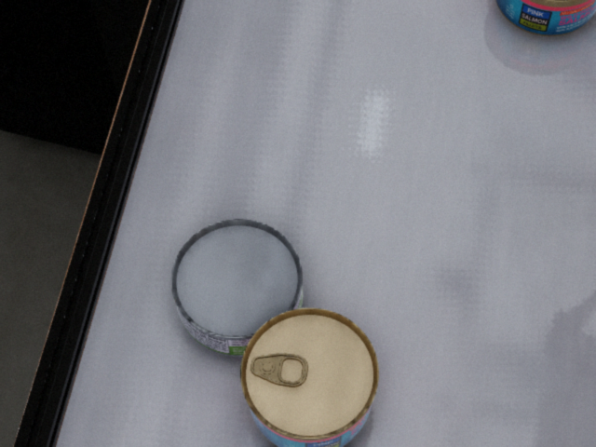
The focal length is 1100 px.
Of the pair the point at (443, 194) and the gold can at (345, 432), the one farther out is the point at (443, 194).
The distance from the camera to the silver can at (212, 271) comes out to 71.8 centimetres.
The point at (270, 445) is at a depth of 69.6 centimetres.
